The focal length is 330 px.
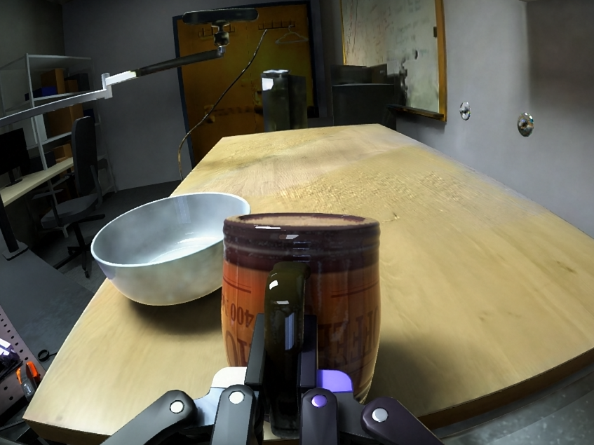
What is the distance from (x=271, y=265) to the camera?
142mm

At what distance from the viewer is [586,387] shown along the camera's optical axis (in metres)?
0.152

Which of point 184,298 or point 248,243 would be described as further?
point 184,298

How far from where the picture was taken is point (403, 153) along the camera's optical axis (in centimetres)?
78.6

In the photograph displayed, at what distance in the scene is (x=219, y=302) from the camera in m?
0.304

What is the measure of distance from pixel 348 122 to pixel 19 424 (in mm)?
1981

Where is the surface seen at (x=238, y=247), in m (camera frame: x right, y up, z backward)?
(-0.028, -0.012, -0.152)

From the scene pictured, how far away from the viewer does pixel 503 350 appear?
0.667 feet

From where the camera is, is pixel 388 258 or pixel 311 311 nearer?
pixel 311 311

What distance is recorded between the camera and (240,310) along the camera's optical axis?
151 millimetres

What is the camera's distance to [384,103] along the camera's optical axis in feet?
6.115

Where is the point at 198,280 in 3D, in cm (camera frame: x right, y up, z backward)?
(-8.6, -5.0, -27.4)

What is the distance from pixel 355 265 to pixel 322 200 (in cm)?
38.6

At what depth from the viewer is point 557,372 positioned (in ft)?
0.588

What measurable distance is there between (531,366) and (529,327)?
0.045m

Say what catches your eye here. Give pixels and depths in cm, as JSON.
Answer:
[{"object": "white bowl", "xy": [170, 247], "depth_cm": 39.8}]

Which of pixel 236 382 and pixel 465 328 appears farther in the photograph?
pixel 465 328

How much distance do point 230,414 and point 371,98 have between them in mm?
1996
